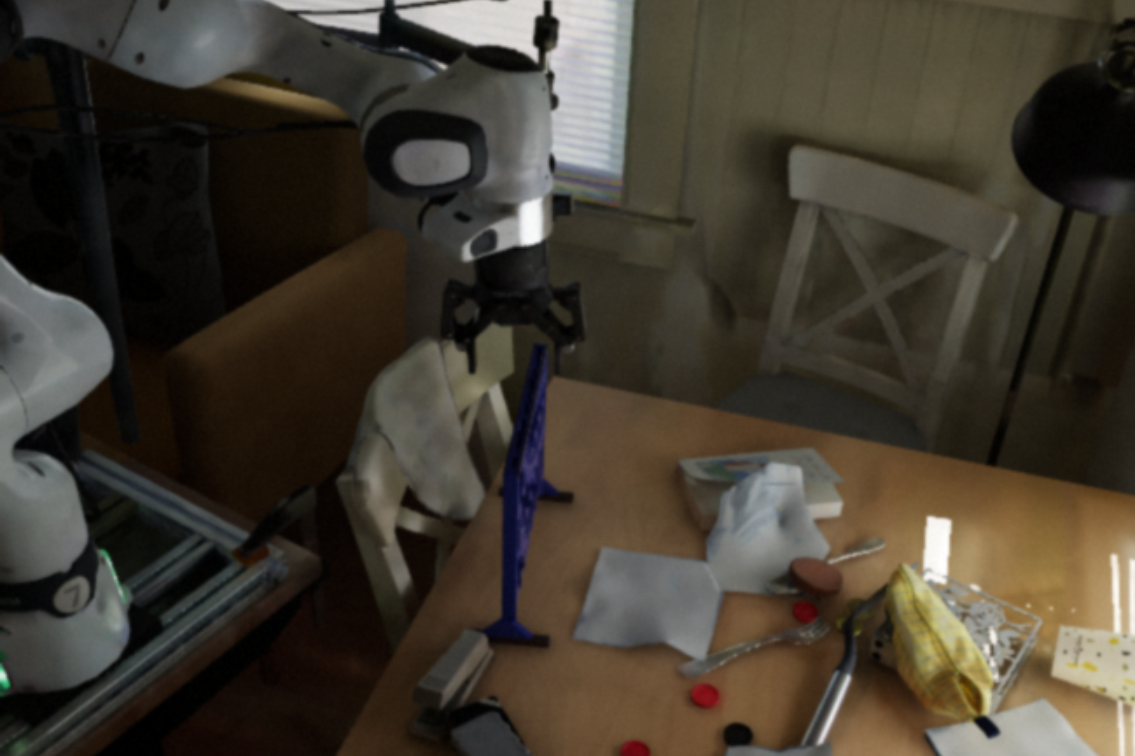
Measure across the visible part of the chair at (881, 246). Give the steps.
Real size ~ 41.4 cm
Endpoints: (831, 377), (909, 173)
Size in the image = sqrt((909 - 831)**2 + (377 - 173)**2) = 218 px
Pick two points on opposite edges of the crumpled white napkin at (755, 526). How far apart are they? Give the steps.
Real size ~ 13.8 cm
Endpoints: (715, 523), (819, 533)
Size in the image = sqrt((819 - 715)**2 + (533 - 523)**2) = 104 px
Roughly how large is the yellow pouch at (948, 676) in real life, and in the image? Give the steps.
Real size ~ 20.1 cm
Endpoints: (888, 581), (983, 732)
Size in the image = sqrt((983 - 888)**2 + (732 - 581)**2) = 178 px
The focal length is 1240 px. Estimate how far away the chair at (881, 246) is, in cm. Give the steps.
Distance from the camera = focal length * real size / size in the image = 1240 * 41.4 / 218 = 235.5 cm
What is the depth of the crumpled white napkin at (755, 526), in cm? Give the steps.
Distance from the camera = focal length * real size / size in the image = 1240 * 13.8 / 104 = 164.5 cm
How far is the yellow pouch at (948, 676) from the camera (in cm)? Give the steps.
Distance from the camera = focal length * real size / size in the image = 1240 * 20.1 / 178 = 140.0 cm
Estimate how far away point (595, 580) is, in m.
1.516
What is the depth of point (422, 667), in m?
1.393
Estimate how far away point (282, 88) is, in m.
2.431
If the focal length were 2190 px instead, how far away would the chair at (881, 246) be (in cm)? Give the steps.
Distance from the camera = focal length * real size / size in the image = 2190 * 41.4 / 218 = 415.9 cm
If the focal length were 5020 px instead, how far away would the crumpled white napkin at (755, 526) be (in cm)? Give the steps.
Distance from the camera = focal length * real size / size in the image = 5020 * 13.8 / 104 = 666.1 cm
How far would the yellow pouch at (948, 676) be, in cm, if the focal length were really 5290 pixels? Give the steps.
Distance from the camera = focal length * real size / size in the image = 5290 * 20.1 / 178 = 597.4 cm
